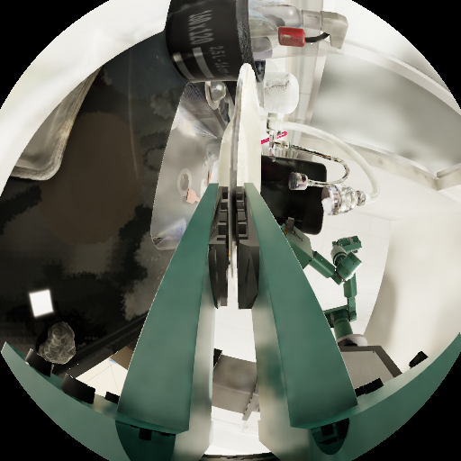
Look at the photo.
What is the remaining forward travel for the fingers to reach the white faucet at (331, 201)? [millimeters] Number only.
172
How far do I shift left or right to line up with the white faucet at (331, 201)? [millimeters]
right: 167
